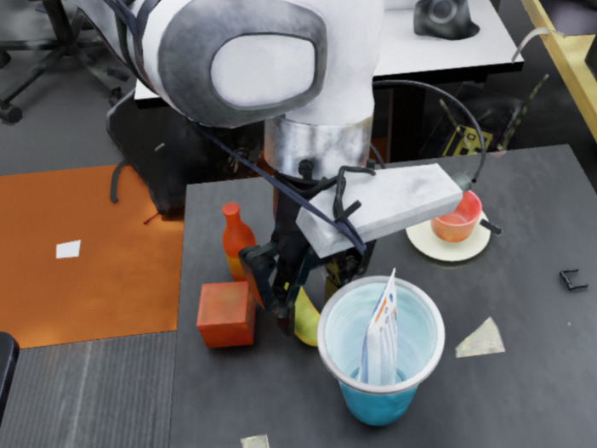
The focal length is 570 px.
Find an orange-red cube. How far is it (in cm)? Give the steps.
Position in the image: (236, 320)
Endpoints: (224, 283), (228, 345)
Size in pixels = √((228 − 224)² + (345 − 283)²) = 62 px
Real size ≈ 6.2 cm
Distance from the camera = focal length × real size / size in pixels = 570 × 6.2 / 62 = 57.0 cm
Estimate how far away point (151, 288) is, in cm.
148.7
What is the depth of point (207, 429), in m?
0.51
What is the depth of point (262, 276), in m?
0.48
